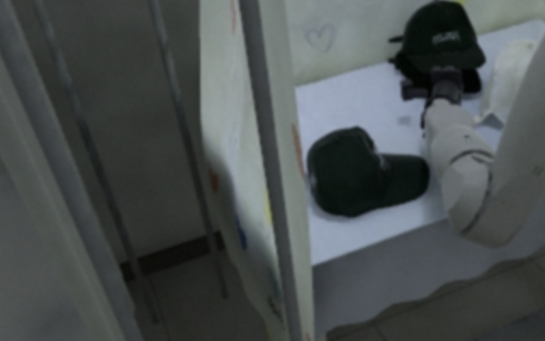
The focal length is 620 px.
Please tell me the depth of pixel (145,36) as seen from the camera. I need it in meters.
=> 1.72 meters
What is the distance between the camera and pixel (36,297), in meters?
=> 1.14 meters
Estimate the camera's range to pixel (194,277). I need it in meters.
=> 2.15 meters
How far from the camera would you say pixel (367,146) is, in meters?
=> 1.22 meters
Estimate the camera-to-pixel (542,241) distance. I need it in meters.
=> 1.36 meters
